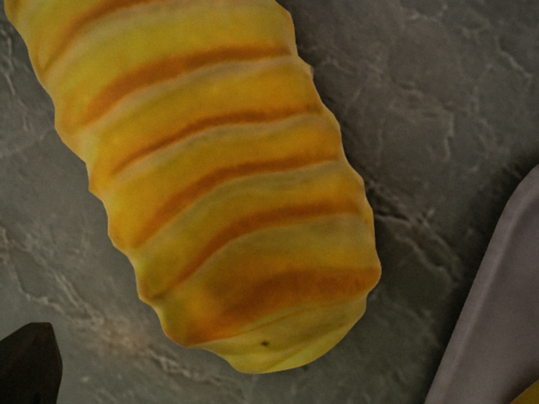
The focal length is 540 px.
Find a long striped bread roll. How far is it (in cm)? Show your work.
Position in the image: (221, 92)
Edge pixels: (103, 205), (325, 106)
Apparent size = √((325 - 103)² + (205 - 106)²) = 243 px
True size ≈ 5.8 cm
Depth = focal length × true size / apparent size = 540 × 5.8 / 243 = 12.9 cm
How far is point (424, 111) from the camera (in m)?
0.157
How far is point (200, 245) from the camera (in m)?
0.121
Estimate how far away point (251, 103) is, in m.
0.119
